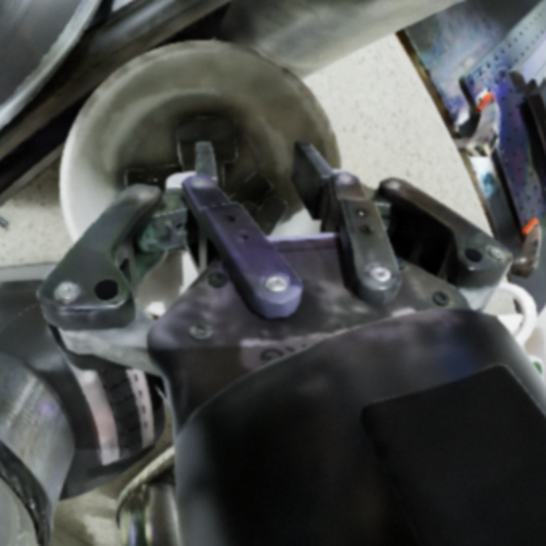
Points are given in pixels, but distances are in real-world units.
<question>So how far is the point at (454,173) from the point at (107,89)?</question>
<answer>It comes to 329 mm.</answer>
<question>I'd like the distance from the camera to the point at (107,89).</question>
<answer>Looks like 157 mm.</answer>
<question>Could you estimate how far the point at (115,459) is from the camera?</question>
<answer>Around 218 mm.</answer>
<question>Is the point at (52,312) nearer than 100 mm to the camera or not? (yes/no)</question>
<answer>Yes.</answer>
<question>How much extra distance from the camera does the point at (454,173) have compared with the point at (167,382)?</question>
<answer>268 mm farther.</answer>
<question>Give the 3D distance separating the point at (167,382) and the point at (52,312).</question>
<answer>31 mm or so.</answer>
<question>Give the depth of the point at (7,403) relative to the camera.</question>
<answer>Looks like 133 mm.</answer>
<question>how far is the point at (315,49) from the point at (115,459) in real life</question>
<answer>Estimated: 275 mm.</answer>
